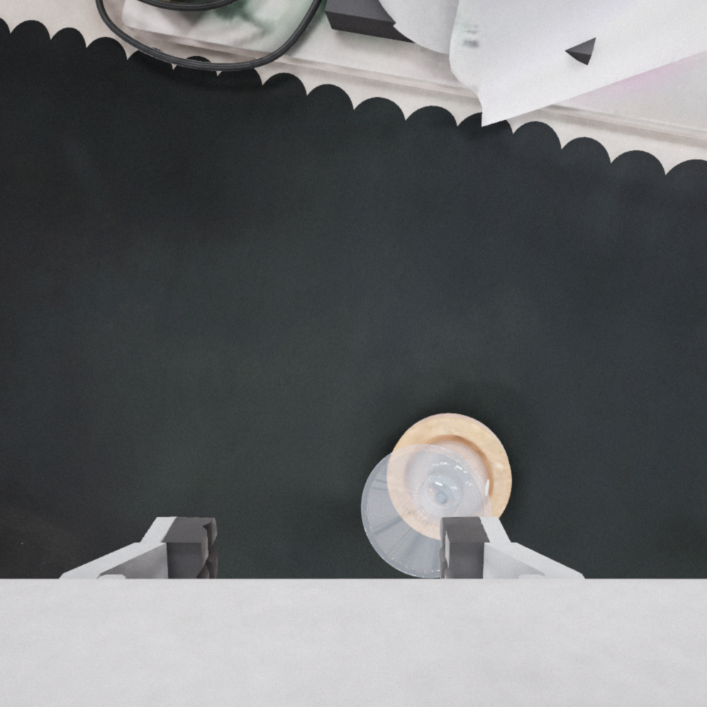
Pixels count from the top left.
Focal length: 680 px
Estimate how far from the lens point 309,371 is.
483 mm
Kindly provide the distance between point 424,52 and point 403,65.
16 mm
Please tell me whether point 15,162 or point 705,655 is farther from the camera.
point 15,162
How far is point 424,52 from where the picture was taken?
459 mm
